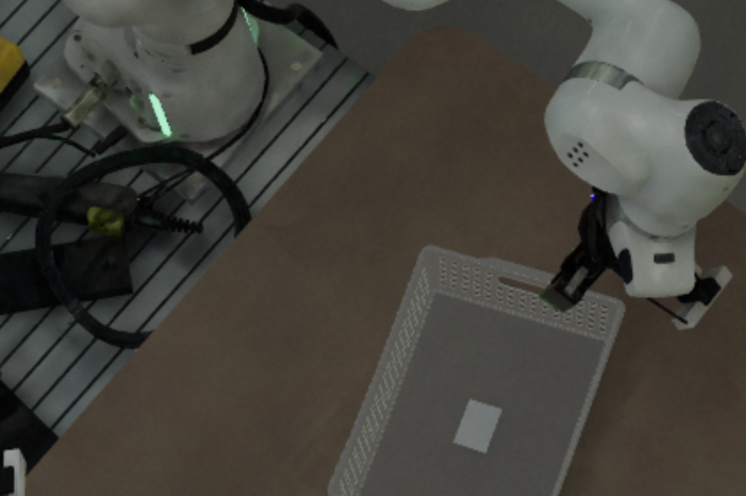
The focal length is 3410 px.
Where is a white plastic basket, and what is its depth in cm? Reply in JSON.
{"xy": [511, 399], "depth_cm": 339.2}
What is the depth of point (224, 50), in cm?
355.1
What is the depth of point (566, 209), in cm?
348.1
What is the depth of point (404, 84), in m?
3.550
